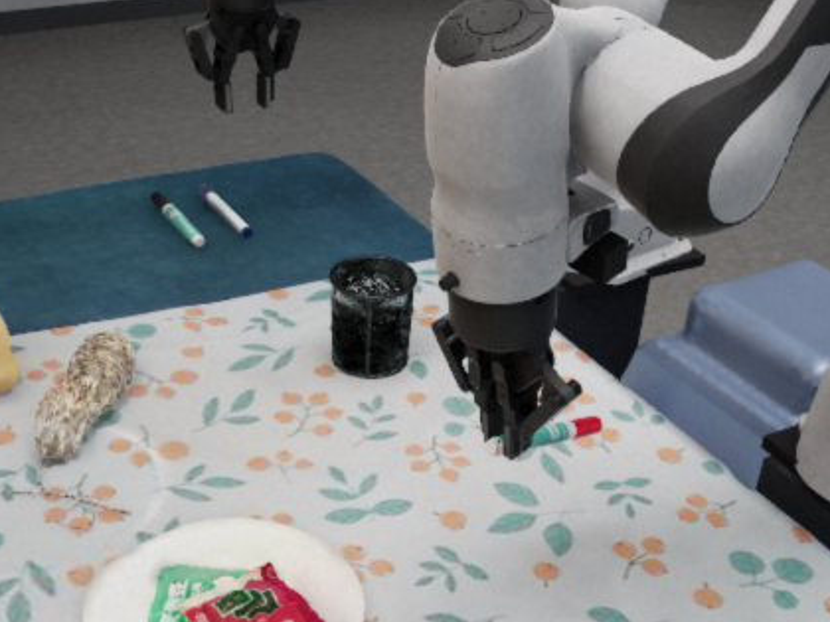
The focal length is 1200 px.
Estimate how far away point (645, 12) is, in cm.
123.3
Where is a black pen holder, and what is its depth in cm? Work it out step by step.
Pixel: (388, 352)
Endpoints: (372, 255), (372, 378)
Apparent size = 378 - 255 = 123 px
Real size ≈ 13.1 cm
Depth = focal length · real size / apparent size = 1200 · 13.1 / 123 = 127.8 cm
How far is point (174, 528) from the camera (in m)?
1.037
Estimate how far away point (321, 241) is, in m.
1.504
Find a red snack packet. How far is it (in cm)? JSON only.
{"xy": [248, 611], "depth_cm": 93.0}
